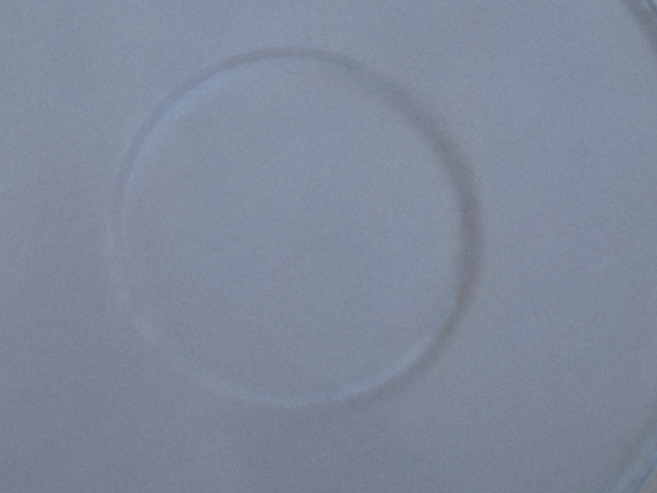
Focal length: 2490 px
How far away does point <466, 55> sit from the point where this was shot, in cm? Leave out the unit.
46.2
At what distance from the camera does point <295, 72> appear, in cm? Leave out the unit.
46.1
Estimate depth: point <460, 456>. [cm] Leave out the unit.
45.5
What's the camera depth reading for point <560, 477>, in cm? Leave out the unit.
45.5
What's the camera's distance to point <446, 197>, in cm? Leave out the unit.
45.9
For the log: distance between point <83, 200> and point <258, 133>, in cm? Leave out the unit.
3.4
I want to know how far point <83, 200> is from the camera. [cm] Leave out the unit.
45.6
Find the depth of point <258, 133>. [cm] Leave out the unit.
45.9
